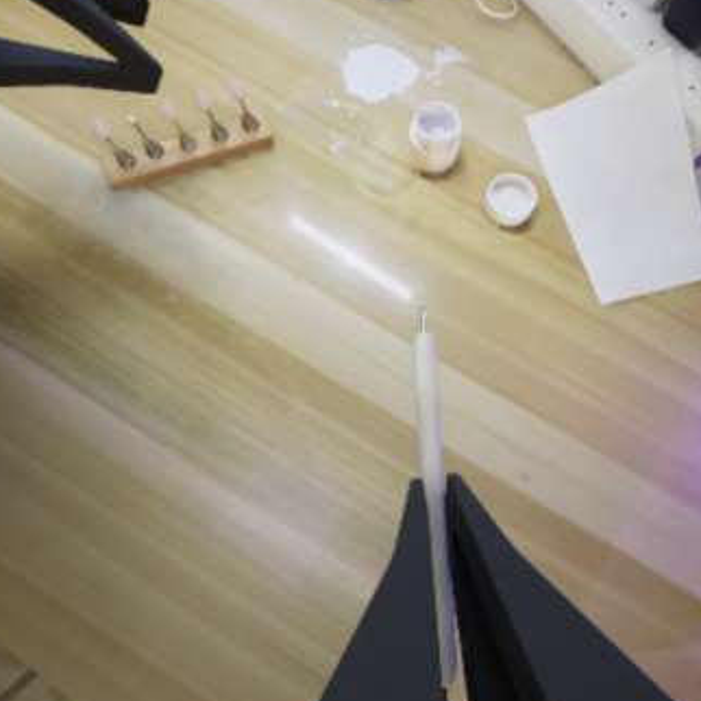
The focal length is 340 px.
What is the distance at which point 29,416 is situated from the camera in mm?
229

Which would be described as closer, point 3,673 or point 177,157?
point 177,157

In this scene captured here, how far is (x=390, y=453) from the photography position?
0.200 meters

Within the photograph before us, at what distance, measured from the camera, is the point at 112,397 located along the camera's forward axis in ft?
0.746

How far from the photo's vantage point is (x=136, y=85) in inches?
7.58

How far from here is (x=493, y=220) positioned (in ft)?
0.784

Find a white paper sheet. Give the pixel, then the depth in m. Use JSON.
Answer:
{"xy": [630, 190], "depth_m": 0.232}

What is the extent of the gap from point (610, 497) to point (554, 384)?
75 mm

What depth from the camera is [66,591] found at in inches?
7.77

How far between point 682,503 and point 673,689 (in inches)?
3.95

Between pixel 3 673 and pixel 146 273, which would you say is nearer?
pixel 146 273

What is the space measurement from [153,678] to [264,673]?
5.8cm

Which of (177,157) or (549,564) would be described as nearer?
(549,564)

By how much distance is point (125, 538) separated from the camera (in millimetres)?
202

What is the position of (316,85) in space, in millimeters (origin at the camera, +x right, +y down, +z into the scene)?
(-17, -189, 283)

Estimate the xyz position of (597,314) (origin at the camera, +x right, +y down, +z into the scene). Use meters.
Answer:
(0.169, -0.021, 0.212)

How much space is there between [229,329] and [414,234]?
138mm

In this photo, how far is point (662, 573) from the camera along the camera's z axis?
163 millimetres
